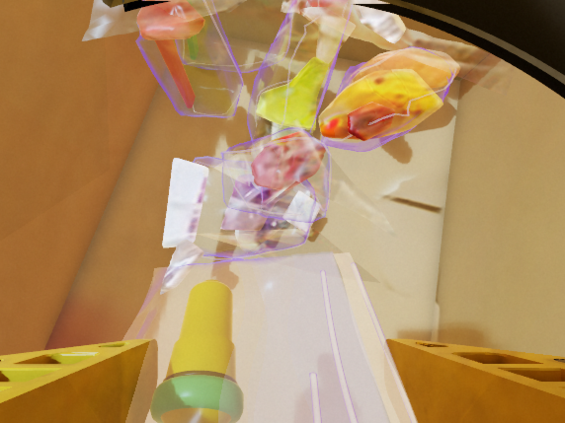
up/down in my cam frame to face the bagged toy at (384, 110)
Up
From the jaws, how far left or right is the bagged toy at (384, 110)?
82 millimetres right
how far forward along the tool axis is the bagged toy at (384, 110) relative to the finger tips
108 millimetres
